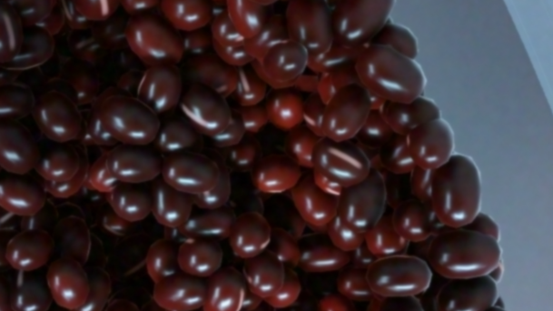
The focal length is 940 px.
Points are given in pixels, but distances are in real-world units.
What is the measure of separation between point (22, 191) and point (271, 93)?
0.035 m

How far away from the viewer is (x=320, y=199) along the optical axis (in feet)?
0.407

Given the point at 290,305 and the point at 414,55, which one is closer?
the point at 414,55

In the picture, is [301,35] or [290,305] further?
[290,305]

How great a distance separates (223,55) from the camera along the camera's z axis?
117 mm

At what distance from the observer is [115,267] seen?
0.133 m

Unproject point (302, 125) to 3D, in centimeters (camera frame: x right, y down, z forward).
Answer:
(0.4, -0.4, 12.7)

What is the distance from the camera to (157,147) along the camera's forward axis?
11.5cm

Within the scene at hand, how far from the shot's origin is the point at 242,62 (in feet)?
0.384

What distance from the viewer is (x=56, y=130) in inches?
4.51

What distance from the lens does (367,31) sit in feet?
0.357

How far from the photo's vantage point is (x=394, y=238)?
0.413ft

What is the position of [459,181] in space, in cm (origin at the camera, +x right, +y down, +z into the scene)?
(2.1, 0.3, 11.3)

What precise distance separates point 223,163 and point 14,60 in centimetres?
2.9

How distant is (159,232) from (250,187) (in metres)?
0.017

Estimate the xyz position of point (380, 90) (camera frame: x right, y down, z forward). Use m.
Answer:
(0.012, -0.007, 0.109)

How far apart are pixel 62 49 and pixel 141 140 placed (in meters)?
0.024

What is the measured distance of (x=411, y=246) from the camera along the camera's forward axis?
0.425 ft

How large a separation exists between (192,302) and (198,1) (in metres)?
0.037

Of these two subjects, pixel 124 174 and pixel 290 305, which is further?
pixel 290 305

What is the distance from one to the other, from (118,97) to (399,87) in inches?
1.31
